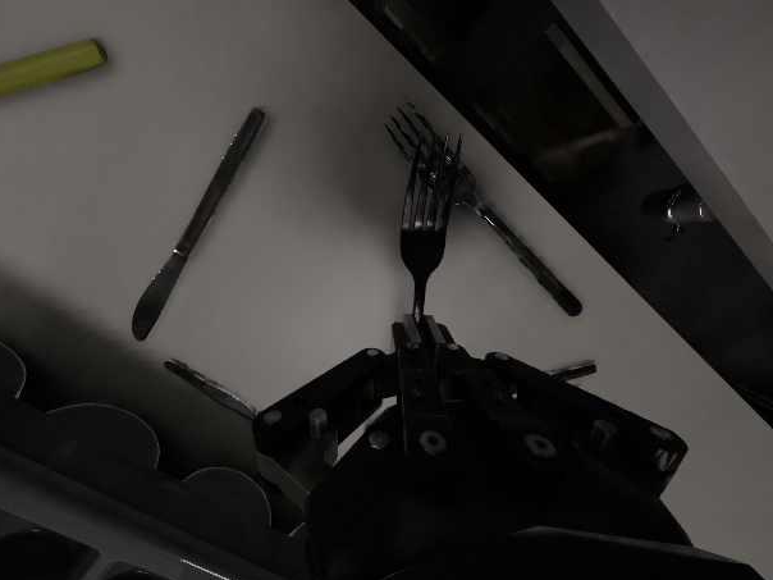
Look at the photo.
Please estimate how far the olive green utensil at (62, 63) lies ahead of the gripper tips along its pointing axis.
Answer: Approximately 5.7cm
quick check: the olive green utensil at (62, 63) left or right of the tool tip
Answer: Left
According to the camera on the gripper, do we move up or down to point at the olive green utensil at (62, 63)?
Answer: Up
